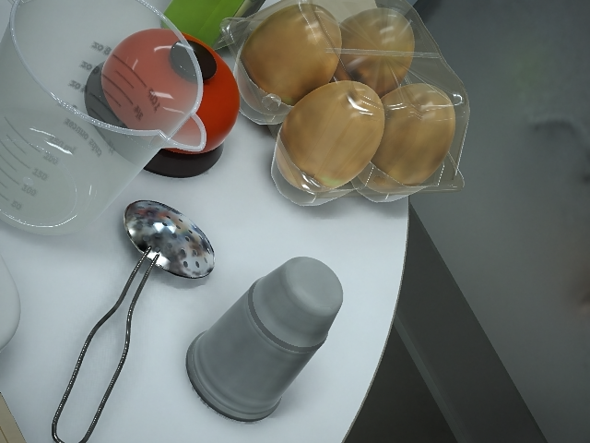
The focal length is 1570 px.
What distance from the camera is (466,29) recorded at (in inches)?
69.54

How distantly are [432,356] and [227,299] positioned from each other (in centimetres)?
116.8

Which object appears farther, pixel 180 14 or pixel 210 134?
pixel 180 14

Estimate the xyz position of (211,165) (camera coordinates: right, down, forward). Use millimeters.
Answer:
(-39, -26, 735)

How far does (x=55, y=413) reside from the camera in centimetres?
60.4

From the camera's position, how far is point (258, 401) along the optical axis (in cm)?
64.6

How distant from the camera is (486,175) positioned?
1760 millimetres

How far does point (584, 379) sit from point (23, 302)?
1129mm

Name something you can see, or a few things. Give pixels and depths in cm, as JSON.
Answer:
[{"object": "grey shaker", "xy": [294, 305], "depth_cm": 61.3}, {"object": "metal kitchen utensil", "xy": [178, 265], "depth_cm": 67.5}]

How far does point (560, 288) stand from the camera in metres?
1.690

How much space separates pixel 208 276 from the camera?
0.696 metres

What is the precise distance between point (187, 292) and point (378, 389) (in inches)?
44.43

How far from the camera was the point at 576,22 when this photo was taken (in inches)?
64.87

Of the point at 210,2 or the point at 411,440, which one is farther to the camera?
the point at 411,440

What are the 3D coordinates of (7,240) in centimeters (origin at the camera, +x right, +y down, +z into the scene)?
(-11.8, 0.8, 64.9)

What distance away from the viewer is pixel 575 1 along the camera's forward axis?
5.402ft

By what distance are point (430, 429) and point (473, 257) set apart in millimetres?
202

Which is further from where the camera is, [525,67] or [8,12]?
[525,67]
